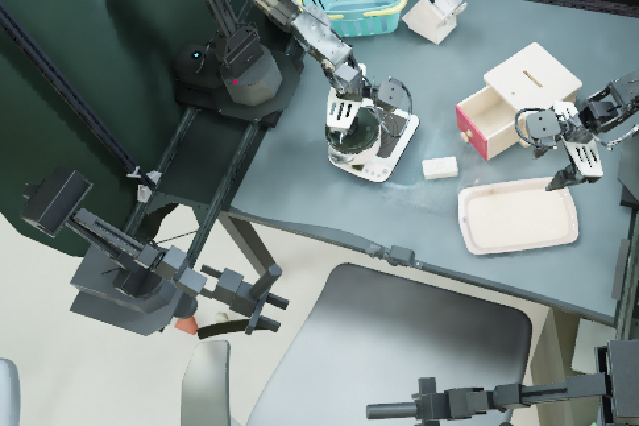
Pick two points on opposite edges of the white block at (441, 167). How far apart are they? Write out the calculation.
Real size ≈ 7.2 cm
Edges: (423, 170), (457, 165)
Size in the image = √((457 - 423)² + (170 - 165)²) = 34 px
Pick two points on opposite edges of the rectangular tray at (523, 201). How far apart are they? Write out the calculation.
Real size ≈ 23.4 cm
Edges: (460, 222), (575, 208)
Size in the image = √((575 - 460)² + (222 - 208)²) = 116 px
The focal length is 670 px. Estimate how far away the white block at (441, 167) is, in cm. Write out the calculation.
Distance from the camera = focal length × real size / size in the image = 670 × 7.2 / 34 = 141.9 cm
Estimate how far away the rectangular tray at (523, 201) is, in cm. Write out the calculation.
Distance from the camera = focal length × real size / size in the image = 670 × 23.4 / 116 = 135.2 cm
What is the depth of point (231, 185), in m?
1.49
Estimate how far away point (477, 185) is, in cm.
142.4
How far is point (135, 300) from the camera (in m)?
1.29
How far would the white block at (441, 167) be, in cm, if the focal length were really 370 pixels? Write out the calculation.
Distance from the camera = focal length × real size / size in the image = 370 × 7.2 / 34 = 78.4 cm
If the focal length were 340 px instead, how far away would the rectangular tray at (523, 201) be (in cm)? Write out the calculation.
Distance from the camera = focal length × real size / size in the image = 340 × 23.4 / 116 = 68.6 cm
